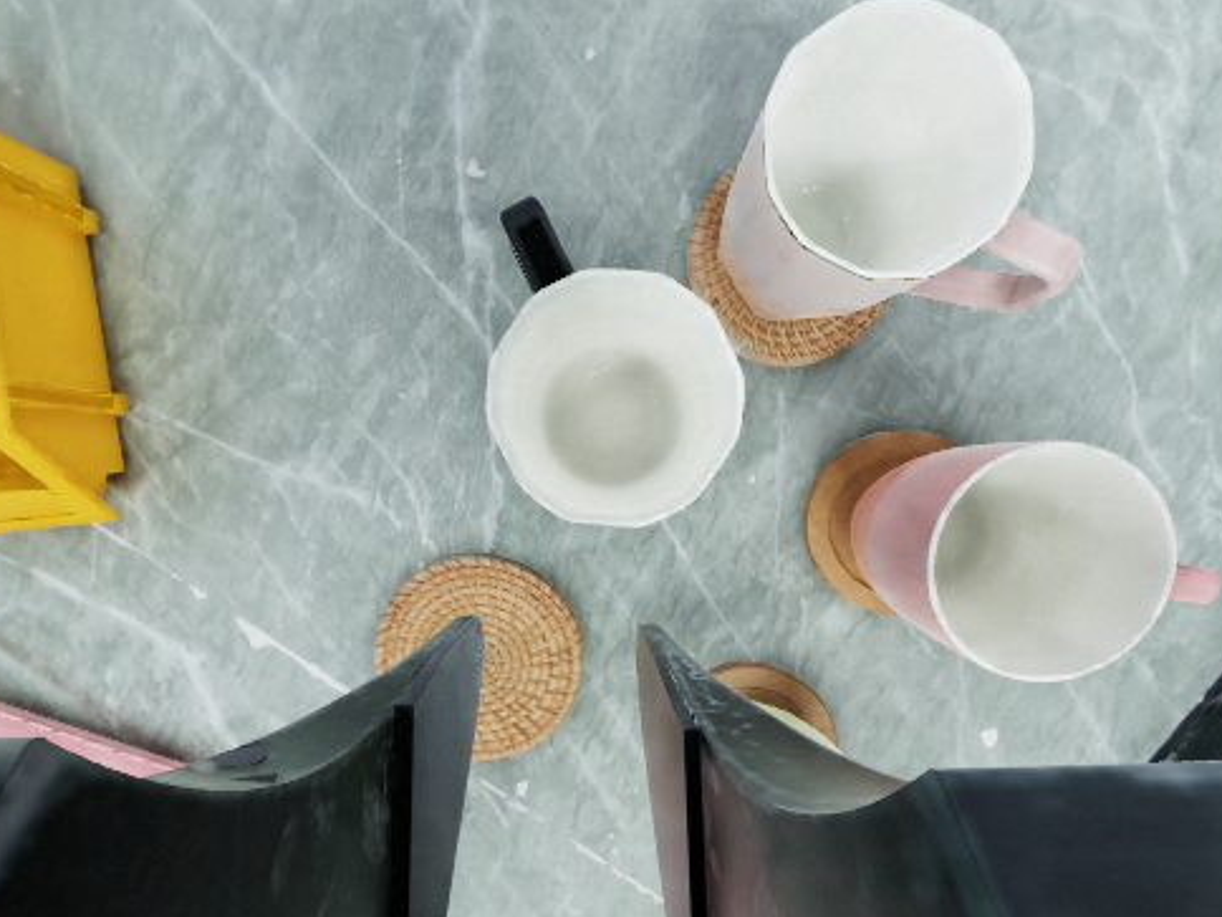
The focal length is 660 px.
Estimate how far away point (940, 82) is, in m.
0.222
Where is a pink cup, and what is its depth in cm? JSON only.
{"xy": [990, 557], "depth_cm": 30.7}
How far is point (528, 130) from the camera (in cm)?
32.1
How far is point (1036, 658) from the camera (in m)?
0.241
